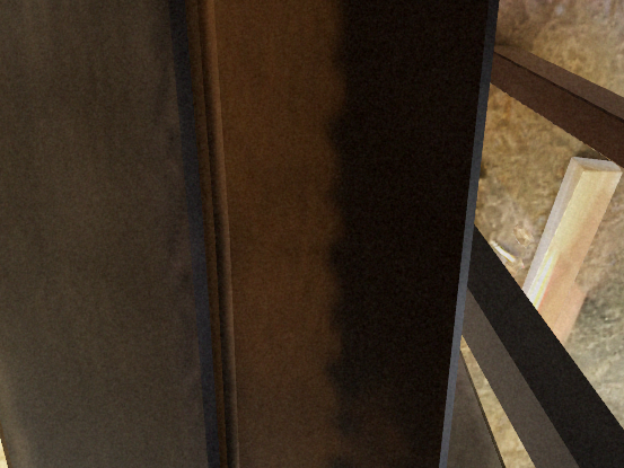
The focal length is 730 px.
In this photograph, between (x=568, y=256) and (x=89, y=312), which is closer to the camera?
(x=89, y=312)

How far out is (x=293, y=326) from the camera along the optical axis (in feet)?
0.179

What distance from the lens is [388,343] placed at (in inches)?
2.21

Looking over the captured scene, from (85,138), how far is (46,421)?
0.023 m

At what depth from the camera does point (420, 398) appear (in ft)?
0.193

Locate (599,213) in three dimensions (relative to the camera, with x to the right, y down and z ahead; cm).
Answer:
(40.6, -2.9, 103.7)

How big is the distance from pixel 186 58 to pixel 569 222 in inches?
41.34

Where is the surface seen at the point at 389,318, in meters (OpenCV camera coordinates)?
(0.006, 0.006, 0.055)

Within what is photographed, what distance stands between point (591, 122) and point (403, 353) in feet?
2.269

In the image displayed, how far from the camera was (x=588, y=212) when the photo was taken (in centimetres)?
103.0

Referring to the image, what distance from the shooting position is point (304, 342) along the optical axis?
0.055 m

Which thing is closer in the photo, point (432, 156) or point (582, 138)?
point (432, 156)

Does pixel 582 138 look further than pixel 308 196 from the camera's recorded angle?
Yes

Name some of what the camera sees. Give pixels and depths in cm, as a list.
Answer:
- pale wooden block (572, 213): 102.2 cm
- dark brown wooden furniture (608, 115): 66.1 cm

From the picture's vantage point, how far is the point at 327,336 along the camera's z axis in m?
0.055

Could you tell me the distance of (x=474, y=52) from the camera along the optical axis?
0.046m

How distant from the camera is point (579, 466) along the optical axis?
0.419 m
